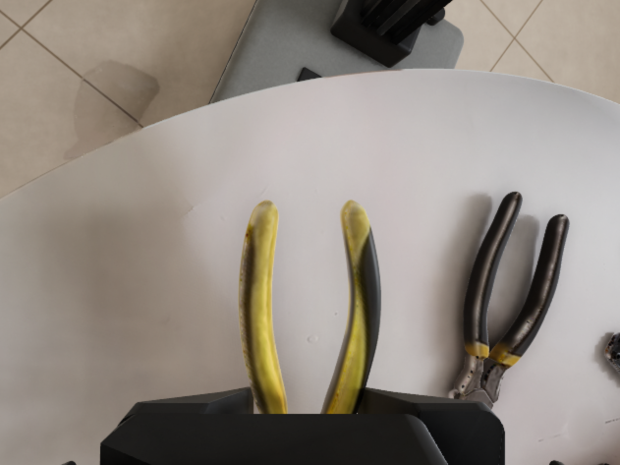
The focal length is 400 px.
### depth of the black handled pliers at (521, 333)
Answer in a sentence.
The camera sees the black handled pliers at (521, 333) at a depth of 23.1 cm.

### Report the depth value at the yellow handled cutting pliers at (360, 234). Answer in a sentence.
The yellow handled cutting pliers at (360, 234) appears at a camera distance of 14.7 cm.

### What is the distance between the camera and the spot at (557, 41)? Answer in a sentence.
By my estimate, the spot at (557, 41) is 125.5 cm from the camera.

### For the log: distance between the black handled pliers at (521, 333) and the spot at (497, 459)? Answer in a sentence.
The straight-line distance between the black handled pliers at (521, 333) and the spot at (497, 459) is 15.4 cm.

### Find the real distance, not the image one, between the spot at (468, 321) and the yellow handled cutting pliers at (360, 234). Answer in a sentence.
A string stretched from the spot at (468, 321) to the yellow handled cutting pliers at (360, 234) would measure 11.4 cm.

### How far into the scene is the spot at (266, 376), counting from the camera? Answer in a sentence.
Along the camera's viewing axis, the spot at (266, 376) is 15.0 cm out.

